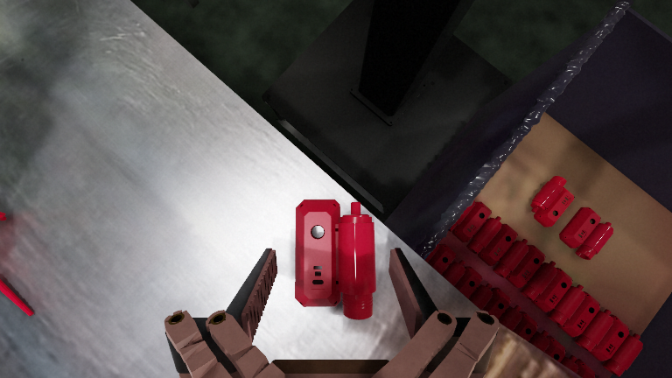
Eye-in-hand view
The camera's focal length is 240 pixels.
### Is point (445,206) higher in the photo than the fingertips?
Yes.

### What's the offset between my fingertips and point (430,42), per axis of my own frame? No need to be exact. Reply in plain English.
16 cm to the right, 22 cm up and 31 cm forward to reach point (430,42).

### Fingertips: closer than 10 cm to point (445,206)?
no

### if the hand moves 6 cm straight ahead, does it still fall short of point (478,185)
yes

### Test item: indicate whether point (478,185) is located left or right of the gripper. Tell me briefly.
Right, that's it.

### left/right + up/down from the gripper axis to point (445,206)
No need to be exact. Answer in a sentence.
The alignment correction needed for point (445,206) in the tool frame is 17 cm to the right and 3 cm down.

